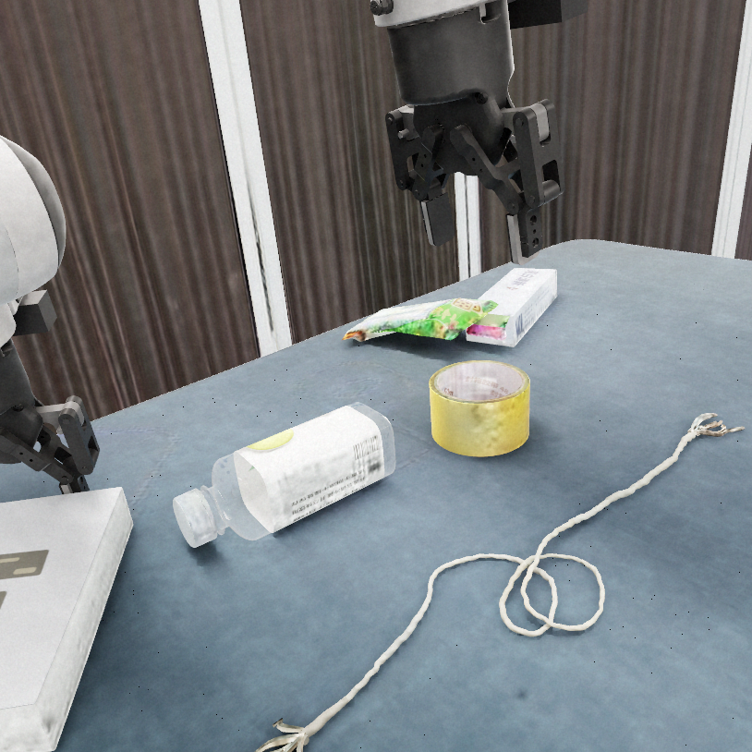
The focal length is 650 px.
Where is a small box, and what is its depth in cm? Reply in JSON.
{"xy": [530, 300], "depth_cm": 82.2}
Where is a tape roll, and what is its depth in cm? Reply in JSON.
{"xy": [500, 416], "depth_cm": 55.9}
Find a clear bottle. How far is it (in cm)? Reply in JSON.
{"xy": [249, 502], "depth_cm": 47.8}
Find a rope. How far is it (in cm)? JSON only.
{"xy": [313, 728], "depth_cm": 34.9}
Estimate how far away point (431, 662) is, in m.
0.385
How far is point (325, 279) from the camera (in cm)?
133.2
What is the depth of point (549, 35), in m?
1.395
